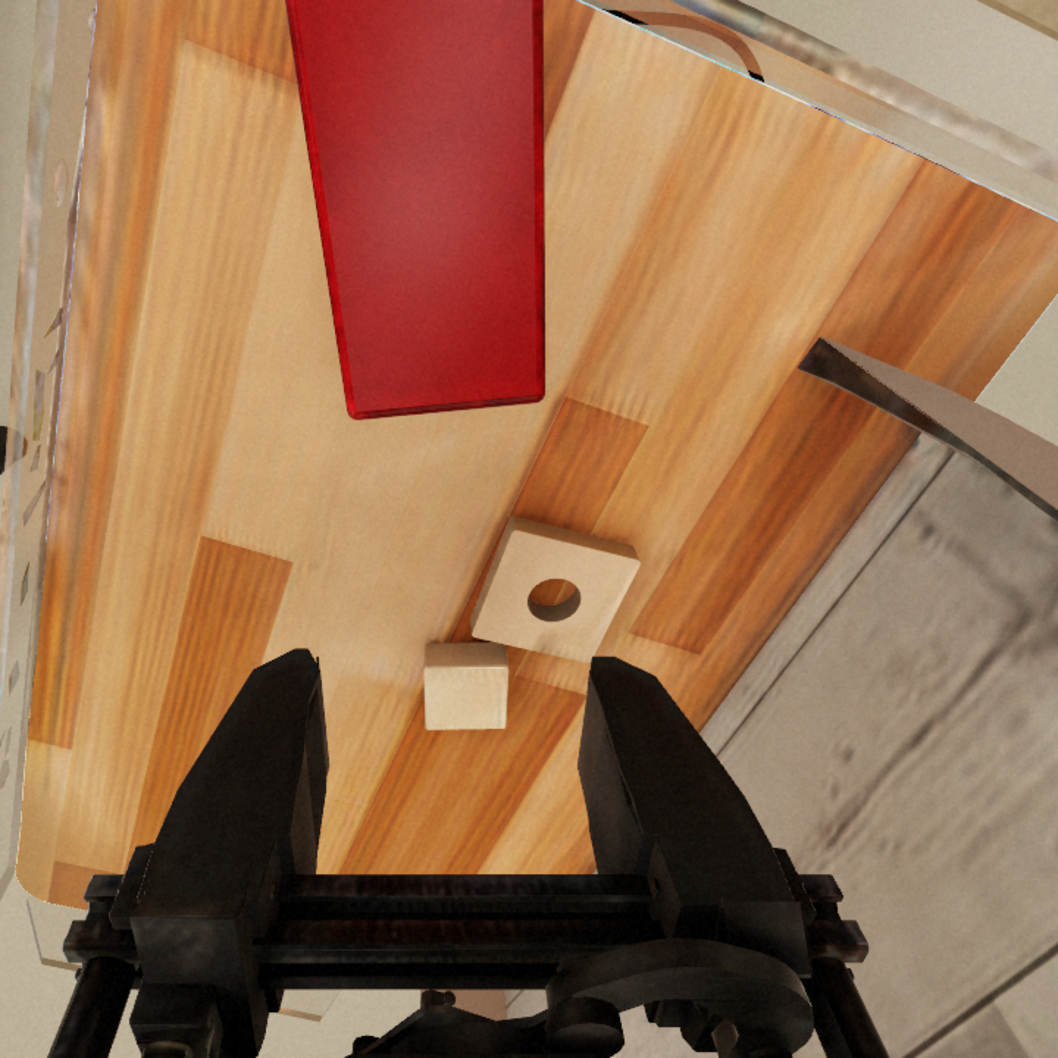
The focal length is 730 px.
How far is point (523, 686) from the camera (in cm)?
27.5
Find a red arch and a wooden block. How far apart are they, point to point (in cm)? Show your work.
Red arch: pixel (406, 229), depth: about 9.8 cm
Wooden block: pixel (585, 610), depth: about 24.5 cm
Offset across the image: about 8.7 cm
Depth offset = 24.5 - 9.8 = 14.7 cm
Distance = sqrt(offset across the image^2 + depth offset^2) = sqrt(8.7^2 + 14.7^2) = 17.1 cm
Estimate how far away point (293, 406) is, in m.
0.219
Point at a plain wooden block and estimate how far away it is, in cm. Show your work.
Pixel: (466, 695)
Edge pixels: (465, 642), (465, 728)
Apparent size = 728 - 642 = 86 px
Actual size: about 3.2 cm
Distance = focal length * actual size / apparent size = 730 * 3.2 / 86 = 27.2 cm
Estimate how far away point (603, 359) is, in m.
0.212
